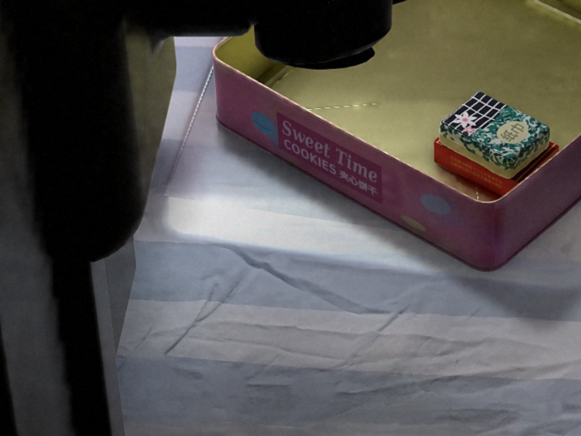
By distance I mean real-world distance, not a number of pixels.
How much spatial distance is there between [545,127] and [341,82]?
0.666 ft

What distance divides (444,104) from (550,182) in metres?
0.171

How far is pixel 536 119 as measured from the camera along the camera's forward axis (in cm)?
247.1

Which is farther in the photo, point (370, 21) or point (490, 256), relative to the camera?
point (490, 256)

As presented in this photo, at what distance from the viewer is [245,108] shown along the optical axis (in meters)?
2.446

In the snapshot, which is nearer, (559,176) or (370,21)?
(370,21)

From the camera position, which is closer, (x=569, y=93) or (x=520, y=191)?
(x=520, y=191)

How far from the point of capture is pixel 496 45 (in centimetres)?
253.8

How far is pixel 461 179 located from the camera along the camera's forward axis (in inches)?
95.49

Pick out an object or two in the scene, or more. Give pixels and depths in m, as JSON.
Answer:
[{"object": "tissue pack", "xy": [468, 129], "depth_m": 2.395}]

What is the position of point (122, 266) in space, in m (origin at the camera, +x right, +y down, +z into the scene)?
(-0.111, 0.032, 2.006)

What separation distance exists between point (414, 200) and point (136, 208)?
0.543 m

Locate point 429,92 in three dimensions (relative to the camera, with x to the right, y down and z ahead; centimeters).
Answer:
(11.4, -10.3, 250.1)

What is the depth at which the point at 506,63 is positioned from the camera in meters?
2.521

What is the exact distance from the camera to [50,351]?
183.5cm

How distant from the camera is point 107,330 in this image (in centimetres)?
194.1

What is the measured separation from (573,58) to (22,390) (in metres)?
0.906

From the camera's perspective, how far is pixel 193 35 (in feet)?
6.133
